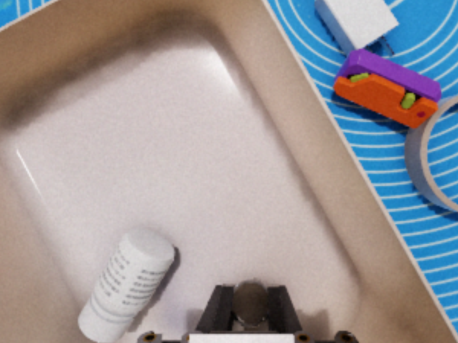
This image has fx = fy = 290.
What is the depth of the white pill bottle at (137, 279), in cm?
17.9
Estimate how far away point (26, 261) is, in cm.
18.1
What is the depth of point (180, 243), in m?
0.210
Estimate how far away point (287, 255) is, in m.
0.210
